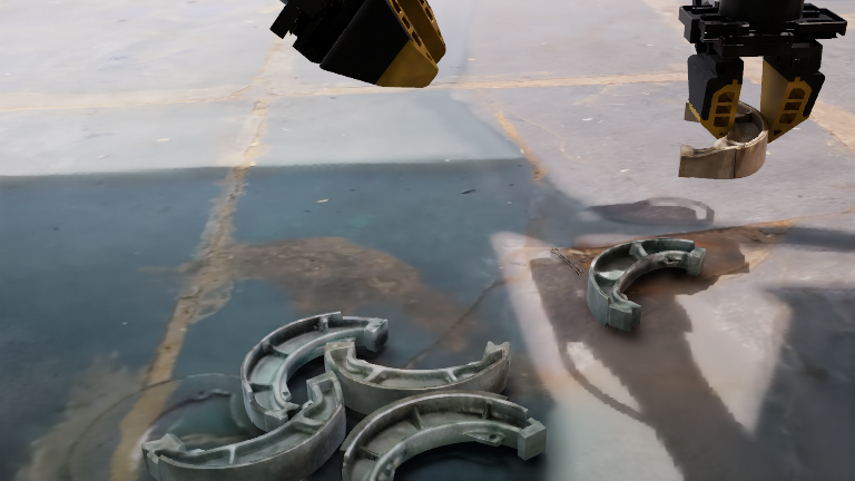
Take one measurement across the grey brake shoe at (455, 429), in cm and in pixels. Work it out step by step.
True size ≈ 11.3 cm
Opposite edges: (340, 446), (531, 418)
Apparent size = √((531 − 340)² + (446 − 418)²) = 193 px
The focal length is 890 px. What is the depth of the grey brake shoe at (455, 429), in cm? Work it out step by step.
Distance from the camera = focal length × true size ÷ apparent size = 890 × 11.3 ÷ 193 = 52.1 cm
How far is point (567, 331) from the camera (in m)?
0.64
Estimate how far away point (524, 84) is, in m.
1.17
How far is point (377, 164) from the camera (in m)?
0.94
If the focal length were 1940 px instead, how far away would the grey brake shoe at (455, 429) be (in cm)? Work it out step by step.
Distance from the camera = focal length × true size ÷ apparent size = 1940 × 11.3 ÷ 193 = 113.6 cm
